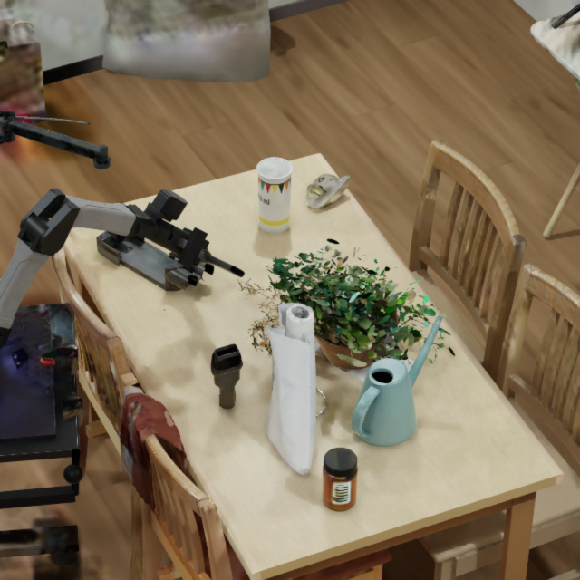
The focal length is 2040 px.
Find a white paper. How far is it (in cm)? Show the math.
Location: (292, 405)
Opposite edges: (290, 302), (290, 467)
Size in pixels = 467 - 302 = 165 px
Physical size ≈ 36.3 cm
Distance = focal length × physical size / size in pixels = 2040 × 36.3 / 165 = 448.8 cm
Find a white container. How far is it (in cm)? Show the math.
Location: (269, 195)
Opposite edges: (274, 157), (274, 232)
Size in pixels = 232 - 157 = 75 px
Physical size ≈ 19.3 cm
Distance = focal length × physical size / size in pixels = 2040 × 19.3 / 75 = 525.0 cm
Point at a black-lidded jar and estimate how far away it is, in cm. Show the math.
Location: (343, 500)
Opposite edges: (322, 488), (356, 489)
Size in pixels = √((356 - 322)² + (489 - 488)²) = 34 px
Physical size ≈ 7.3 cm
Distance = focal length × physical size / size in pixels = 2040 × 7.3 / 34 = 438.0 cm
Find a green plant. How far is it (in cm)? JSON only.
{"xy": [349, 335], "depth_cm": 462.3}
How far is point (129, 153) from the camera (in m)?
6.64
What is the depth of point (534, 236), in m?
6.32
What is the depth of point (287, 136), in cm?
671.9
